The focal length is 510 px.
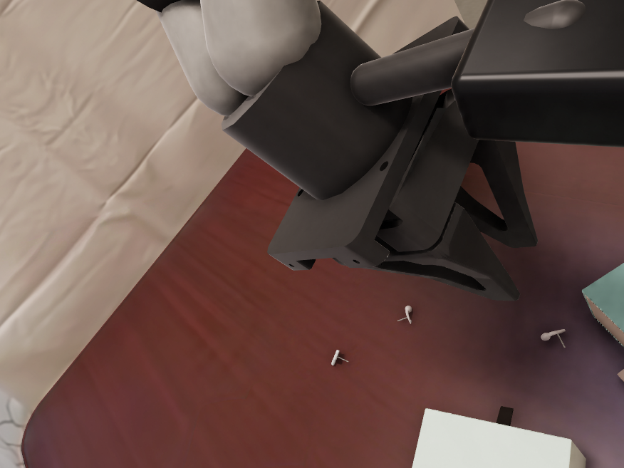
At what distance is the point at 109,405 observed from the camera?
0.54m

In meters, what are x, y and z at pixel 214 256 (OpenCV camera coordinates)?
(-0.113, 0.026, 0.584)

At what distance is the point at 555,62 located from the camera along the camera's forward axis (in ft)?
0.36

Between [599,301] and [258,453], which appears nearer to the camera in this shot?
[599,301]

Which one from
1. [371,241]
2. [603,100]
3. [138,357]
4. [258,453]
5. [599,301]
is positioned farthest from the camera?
[138,357]

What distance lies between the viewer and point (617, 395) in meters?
0.29

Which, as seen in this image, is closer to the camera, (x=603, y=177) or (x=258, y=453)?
(x=603, y=177)

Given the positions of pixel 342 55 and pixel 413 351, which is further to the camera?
pixel 413 351

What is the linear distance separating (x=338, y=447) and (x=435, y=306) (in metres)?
0.12

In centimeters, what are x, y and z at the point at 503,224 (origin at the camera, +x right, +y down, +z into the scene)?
(8.9, -0.5, 24.0)

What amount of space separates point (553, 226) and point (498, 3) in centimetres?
28.0

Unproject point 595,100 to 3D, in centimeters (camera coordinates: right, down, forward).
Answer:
(5.9, -2.8, 10.7)

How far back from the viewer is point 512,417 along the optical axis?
317 millimetres

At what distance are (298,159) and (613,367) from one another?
24.2 centimetres

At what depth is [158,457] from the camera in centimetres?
45.9

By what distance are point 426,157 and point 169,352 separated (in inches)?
16.97

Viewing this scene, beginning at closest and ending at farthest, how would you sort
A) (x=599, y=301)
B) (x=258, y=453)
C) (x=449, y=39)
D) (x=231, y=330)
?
(x=449, y=39) < (x=599, y=301) < (x=258, y=453) < (x=231, y=330)

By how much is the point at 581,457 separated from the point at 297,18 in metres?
0.27

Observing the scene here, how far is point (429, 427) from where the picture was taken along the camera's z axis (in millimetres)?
305

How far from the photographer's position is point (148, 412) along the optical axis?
500mm

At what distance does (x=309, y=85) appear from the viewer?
0.526 feet

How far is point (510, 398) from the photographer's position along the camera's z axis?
0.32 meters

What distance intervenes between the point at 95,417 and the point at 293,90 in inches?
19.83
